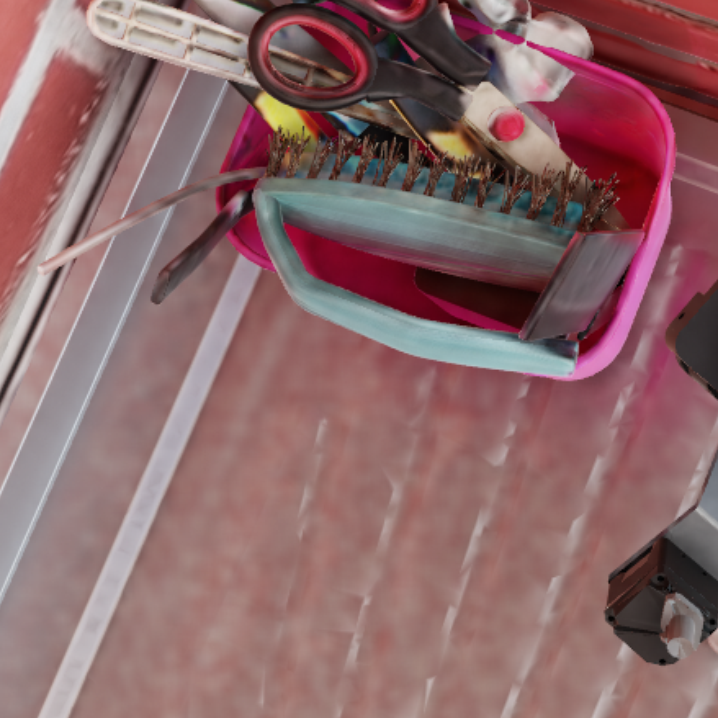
Q: how far apart the teal scrub brush @ (367, 205) and the cream slotted plastic handle @ (185, 46)
Reply in plain English.
A: My estimate is 0.095 metres.
Q: how far apart pixel (483, 20) and pixel (291, 498)
Reply in plain English.
A: My estimate is 0.242 metres.
Q: how far apart pixel (522, 452) and the short dark handle @ (229, 216)
Reply in plain English.
A: My estimate is 0.187 metres.
Q: how far apart pixel (566, 478) and pixel (388, 527)
Reply in plain English.
A: My estimate is 0.083 metres.
Q: how far apart pixel (517, 156) and pixel (378, 439)
Reply in plain English.
A: My estimate is 0.168 metres.
Q: What's the camera depth reading for the short dark handle @ (229, 216)? Reply in plain English.
A: Approximately 0.751 metres.
Q: Work out how far pixel (566, 478) is from the camera's viewpoint. Reply in plain English.
A: About 0.843 metres.
Q: How far away does pixel (483, 20) sit from the point where this was shot? Reply in plain English.
A: It's 0.759 metres away.
